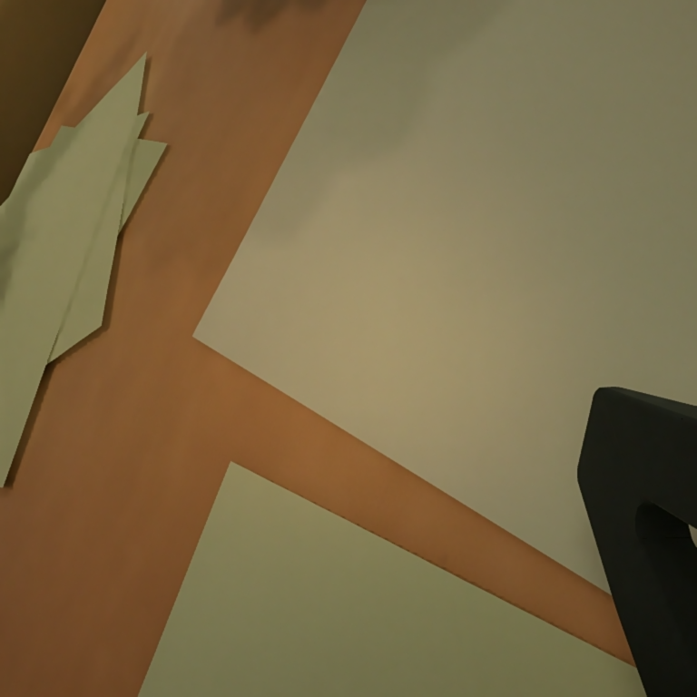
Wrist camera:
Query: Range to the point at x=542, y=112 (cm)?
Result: 19.5
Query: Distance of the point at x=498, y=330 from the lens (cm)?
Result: 17.5
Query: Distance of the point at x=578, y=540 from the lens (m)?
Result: 0.139
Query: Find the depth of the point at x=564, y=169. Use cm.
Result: 18.1
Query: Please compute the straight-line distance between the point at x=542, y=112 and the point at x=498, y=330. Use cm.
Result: 8.0
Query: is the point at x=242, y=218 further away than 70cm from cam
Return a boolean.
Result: False
